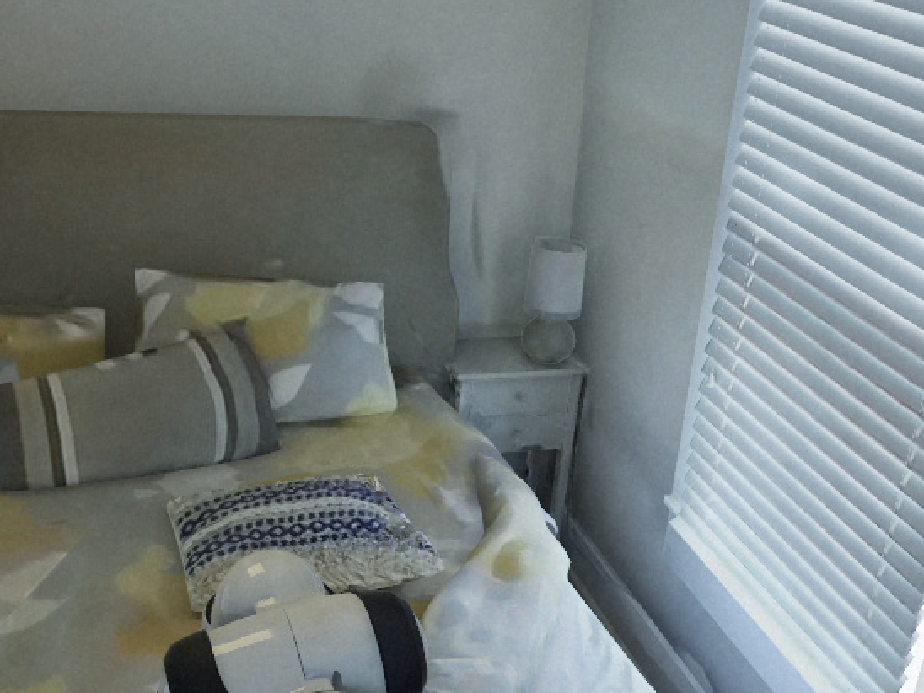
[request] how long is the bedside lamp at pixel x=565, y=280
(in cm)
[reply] about 35 cm
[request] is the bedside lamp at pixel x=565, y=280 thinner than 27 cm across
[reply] yes
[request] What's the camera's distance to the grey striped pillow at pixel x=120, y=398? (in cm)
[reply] about 263 cm
